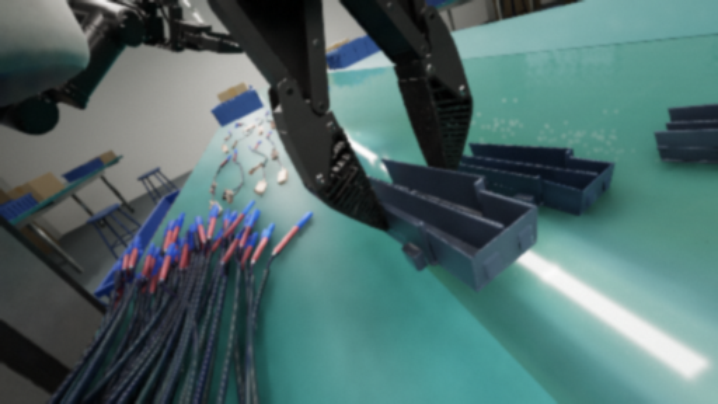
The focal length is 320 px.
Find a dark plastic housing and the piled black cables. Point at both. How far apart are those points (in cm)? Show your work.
Dark plastic housing: pixel (443, 209), depth ≈ 16.2 cm
Piled black cables: pixel (103, 348), depth ≈ 24.5 cm
Difference across the image ≈ 26.6 cm
Depth difference = 24.5 - 16.2 = 8.3 cm
Total distance = sqrt(difference across the image^2 + depth difference^2) = sqrt(26.6^2 + 8.3^2) = 27.9 cm
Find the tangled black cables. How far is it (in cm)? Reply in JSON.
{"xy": [201, 392], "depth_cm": 19.4}
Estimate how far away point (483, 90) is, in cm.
54.0
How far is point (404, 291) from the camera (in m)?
0.23
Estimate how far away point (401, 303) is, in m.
0.22
